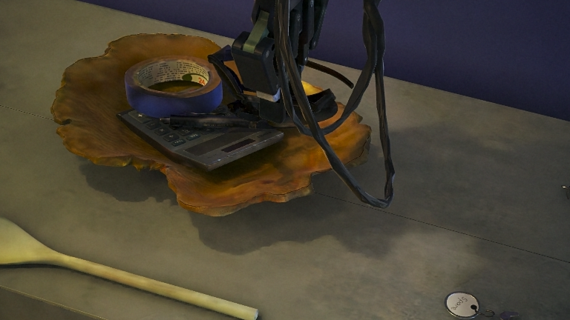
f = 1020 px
### Distance of the spot at <204, 92> from camera < 2000 millimetres?
[1] No [2] Yes
2

### how far away is the wooden spoon at <21, 251> from the camera in this shot
[1] 1281 millimetres [2] 2723 millimetres [3] 879 millimetres [4] 1868 millimetres
3

### What's the distance to the spot at <93, 90> from the camera position?
[1] 1020 millimetres [2] 233 millimetres [3] 487 millimetres
1

### I'd like the distance from the camera to the blue tape roll at <153, 69>.
[1] 1737 millimetres [2] 1045 millimetres
2

